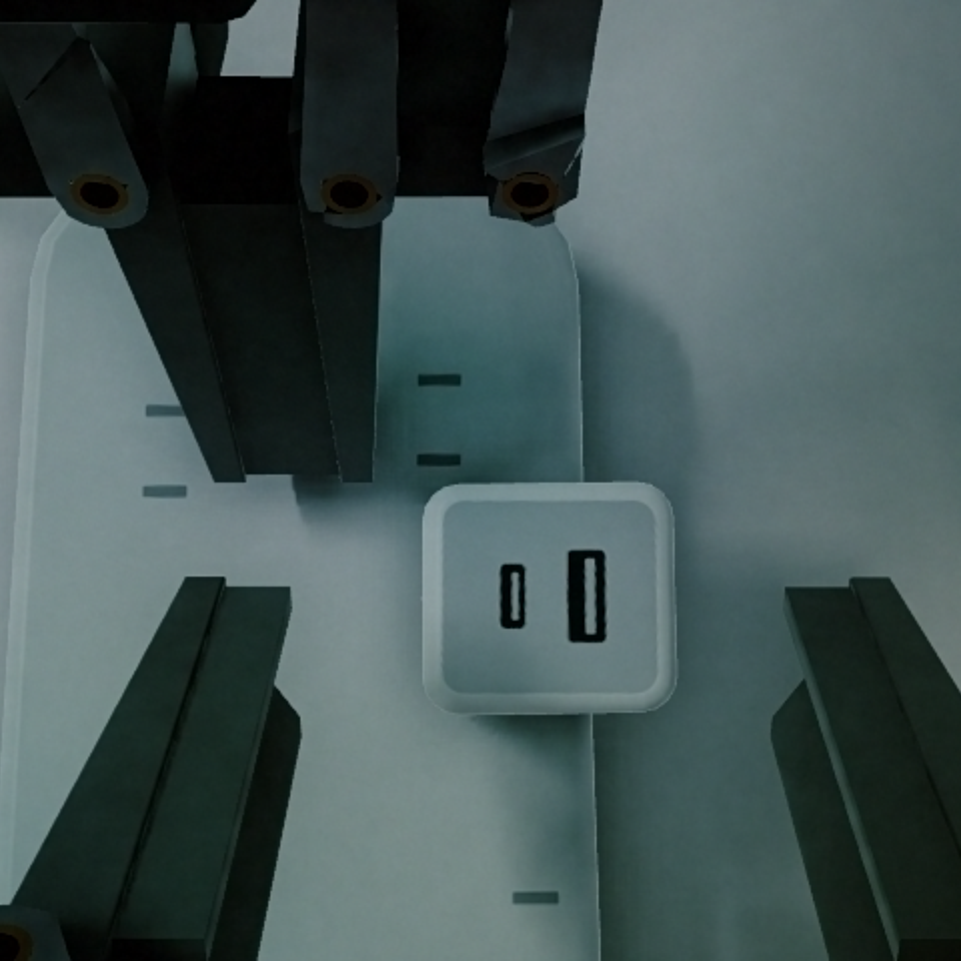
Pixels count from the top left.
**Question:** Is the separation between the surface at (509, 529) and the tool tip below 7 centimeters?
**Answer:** Yep

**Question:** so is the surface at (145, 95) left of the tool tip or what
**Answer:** Yep

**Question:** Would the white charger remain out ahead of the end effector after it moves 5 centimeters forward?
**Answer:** Nope

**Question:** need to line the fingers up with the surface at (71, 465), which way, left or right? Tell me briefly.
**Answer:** That's left.

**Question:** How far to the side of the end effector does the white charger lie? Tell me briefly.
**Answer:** That's 0.3 centimeters left.

